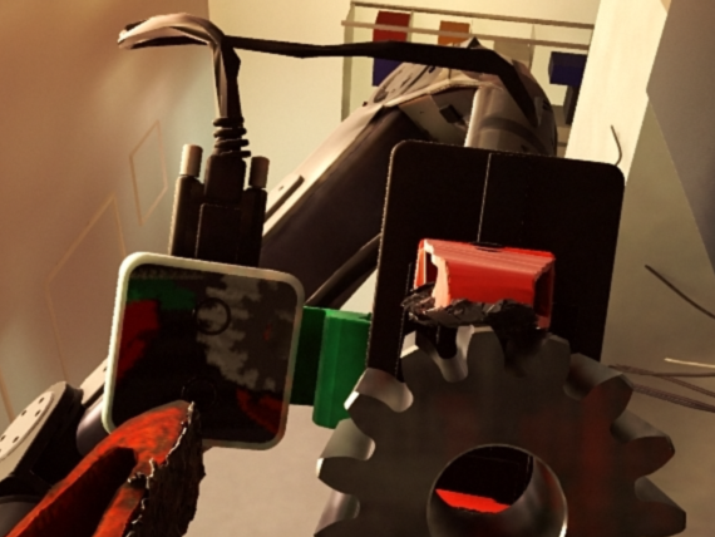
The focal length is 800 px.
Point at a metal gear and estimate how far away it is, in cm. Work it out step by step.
Pixel: (570, 481)
Edge pixels: (317, 462), (667, 462)
Size in the image = 667 - 317 = 350 px
Real size ≈ 3.9 cm
Distance from the camera = focal length × real size / size in the image = 800 × 3.9 / 350 = 8.9 cm
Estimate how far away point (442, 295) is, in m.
0.10
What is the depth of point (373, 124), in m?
0.53
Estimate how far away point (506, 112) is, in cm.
42.4
